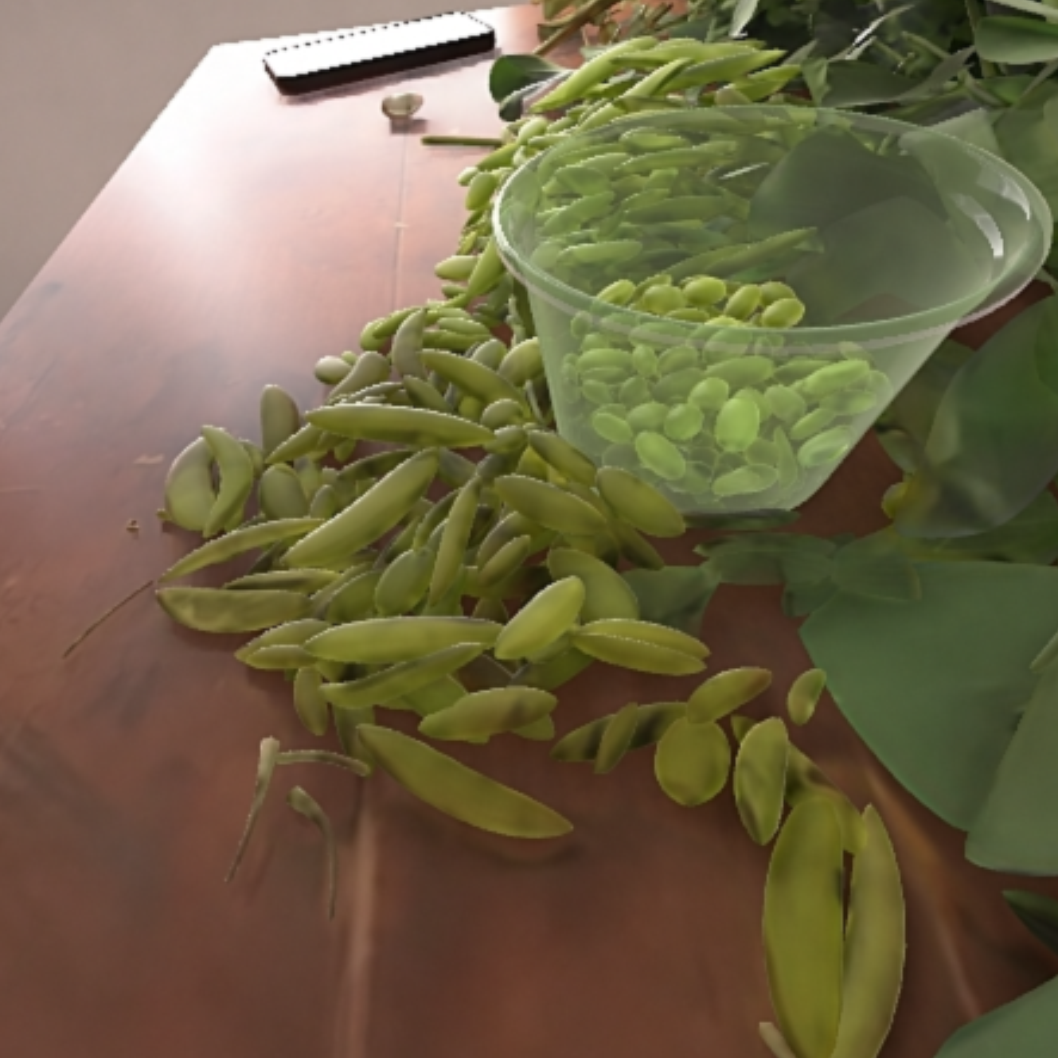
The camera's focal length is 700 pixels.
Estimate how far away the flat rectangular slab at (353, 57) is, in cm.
49.6
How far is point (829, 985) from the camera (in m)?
0.115
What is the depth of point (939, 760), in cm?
13.4
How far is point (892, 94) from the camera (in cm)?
21.7
